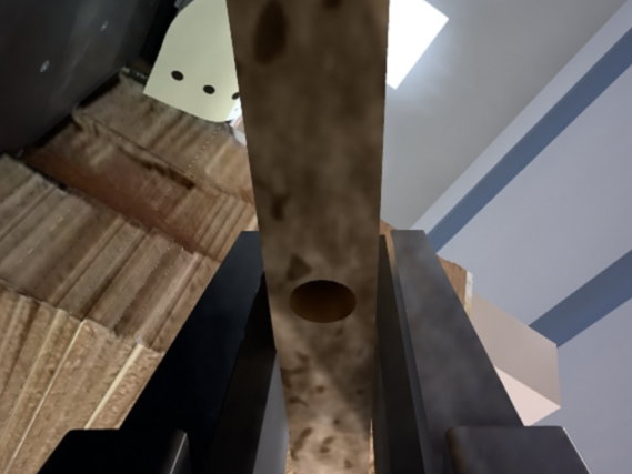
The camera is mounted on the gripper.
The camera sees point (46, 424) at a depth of 46.4 cm.
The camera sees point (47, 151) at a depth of 47.3 cm.
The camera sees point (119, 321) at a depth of 38.7 cm.
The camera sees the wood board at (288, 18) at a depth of 3.2 cm.
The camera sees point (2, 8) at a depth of 31.4 cm.
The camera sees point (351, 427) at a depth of 6.1 cm.
